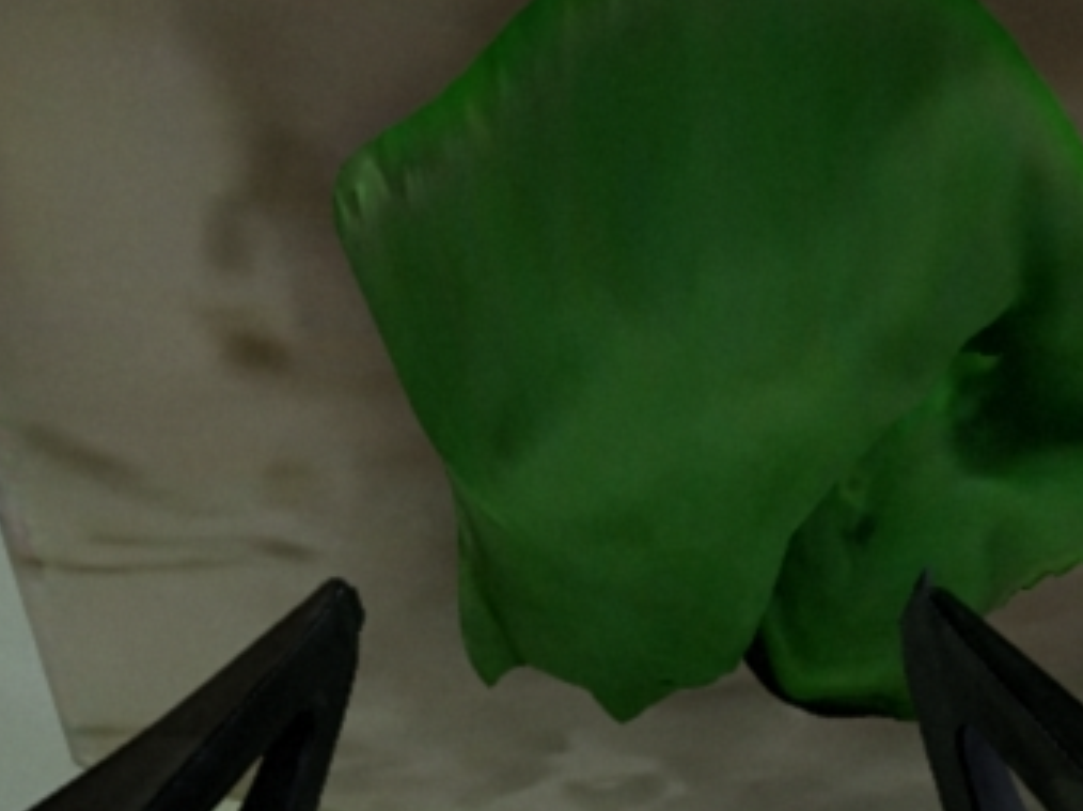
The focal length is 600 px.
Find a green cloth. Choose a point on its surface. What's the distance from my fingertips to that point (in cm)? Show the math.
Where the fingertips would meet: pixel (627, 607), depth ~ 10.3 cm
Green cloth: pixel (837, 296), depth ~ 8.5 cm
Ahead = object depth - fingertip depth = 8.5 - 10.3 = -1.8 cm
Right of the fingertips ~ 2.9 cm
Down from the fingertips ~ -4.9 cm
Total distance = sqrt(ahead**2 + right**2 + down**2) = sqrt((-1.8)**2 + 2.9**2 + (-4.9)**2) = 6.0 cm
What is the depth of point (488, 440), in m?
0.109
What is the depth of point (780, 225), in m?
0.082
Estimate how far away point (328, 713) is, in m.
0.094
